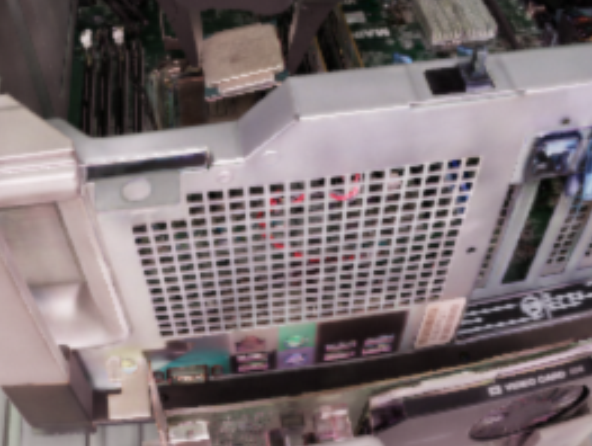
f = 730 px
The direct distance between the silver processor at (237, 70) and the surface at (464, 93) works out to 19 centimeters.
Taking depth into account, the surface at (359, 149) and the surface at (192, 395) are 15 centimeters apart.
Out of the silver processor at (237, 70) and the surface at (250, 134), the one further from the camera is the silver processor at (237, 70).
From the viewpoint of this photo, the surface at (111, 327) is 28 centimeters away.
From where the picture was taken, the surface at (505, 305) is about 34 centimeters away.
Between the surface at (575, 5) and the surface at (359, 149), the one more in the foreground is the surface at (359, 149).
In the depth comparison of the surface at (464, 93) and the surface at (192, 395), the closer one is the surface at (464, 93).
